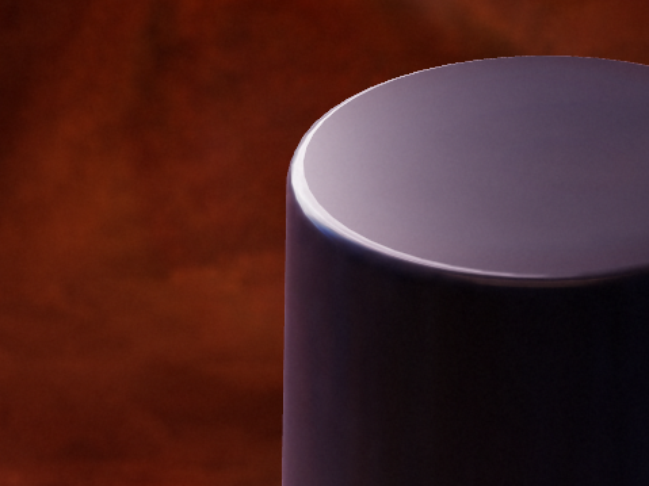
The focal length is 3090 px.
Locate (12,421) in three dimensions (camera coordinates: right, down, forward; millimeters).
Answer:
(-51, 29, 509)

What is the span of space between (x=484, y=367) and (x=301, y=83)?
0.16m

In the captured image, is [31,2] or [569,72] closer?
[569,72]

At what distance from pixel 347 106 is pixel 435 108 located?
10mm

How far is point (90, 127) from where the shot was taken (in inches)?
19.03

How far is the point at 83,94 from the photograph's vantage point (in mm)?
482

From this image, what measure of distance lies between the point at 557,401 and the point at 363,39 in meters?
0.16

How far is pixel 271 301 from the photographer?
1.611 feet

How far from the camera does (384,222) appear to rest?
32.9 centimetres

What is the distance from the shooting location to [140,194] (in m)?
0.49

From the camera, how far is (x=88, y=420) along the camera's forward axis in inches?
20.03

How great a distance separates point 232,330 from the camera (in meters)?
0.49

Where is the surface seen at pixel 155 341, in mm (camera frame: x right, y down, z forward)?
(-27, 16, 497)

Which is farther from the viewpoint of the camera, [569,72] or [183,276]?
[183,276]

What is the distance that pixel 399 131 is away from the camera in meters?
0.35

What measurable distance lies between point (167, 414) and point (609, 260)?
19.8 centimetres

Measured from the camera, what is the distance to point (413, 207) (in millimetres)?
332

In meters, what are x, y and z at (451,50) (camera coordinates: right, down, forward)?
(0.019, -0.029, 0.469)

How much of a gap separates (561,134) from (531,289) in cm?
3.4

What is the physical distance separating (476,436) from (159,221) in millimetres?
168
